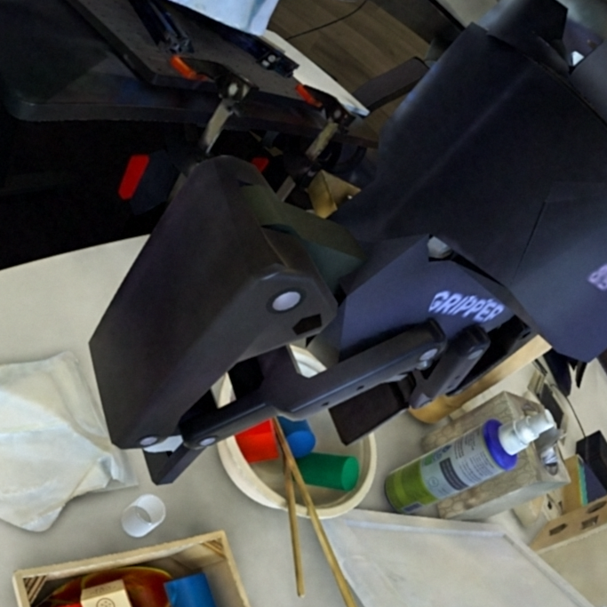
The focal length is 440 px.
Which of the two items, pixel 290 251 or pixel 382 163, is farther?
pixel 382 163

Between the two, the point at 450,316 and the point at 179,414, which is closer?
the point at 179,414

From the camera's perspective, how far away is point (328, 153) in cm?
192.5

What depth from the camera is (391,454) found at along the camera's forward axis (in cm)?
47.0

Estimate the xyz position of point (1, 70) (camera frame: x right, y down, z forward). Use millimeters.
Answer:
(-238, -202, 269)

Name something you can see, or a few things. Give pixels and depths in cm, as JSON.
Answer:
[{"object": "spray bottle", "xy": [458, 462], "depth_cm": 36.5}, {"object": "white napkin", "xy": [2, 467], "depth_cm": 22.8}]

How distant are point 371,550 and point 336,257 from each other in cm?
32.8

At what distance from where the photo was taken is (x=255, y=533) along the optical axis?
0.316 metres

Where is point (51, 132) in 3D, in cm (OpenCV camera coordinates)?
(-106.7, -78.4, 162.2)

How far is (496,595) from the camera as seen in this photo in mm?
318

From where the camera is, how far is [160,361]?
0.069m

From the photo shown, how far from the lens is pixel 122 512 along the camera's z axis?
0.266 metres

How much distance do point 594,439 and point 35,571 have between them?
3.472 feet

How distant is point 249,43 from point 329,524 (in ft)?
2.078

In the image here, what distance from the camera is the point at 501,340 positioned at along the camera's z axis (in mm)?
155

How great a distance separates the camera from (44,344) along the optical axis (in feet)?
1.014

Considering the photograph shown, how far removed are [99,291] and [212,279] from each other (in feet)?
1.169

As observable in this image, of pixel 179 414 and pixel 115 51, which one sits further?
pixel 115 51
